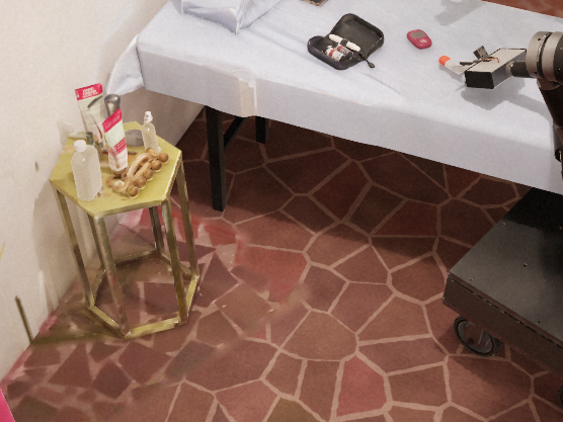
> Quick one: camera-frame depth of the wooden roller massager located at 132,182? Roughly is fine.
229 centimetres
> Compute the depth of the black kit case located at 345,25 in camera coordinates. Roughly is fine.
249 centimetres
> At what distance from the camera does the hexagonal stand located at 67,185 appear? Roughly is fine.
231 centimetres
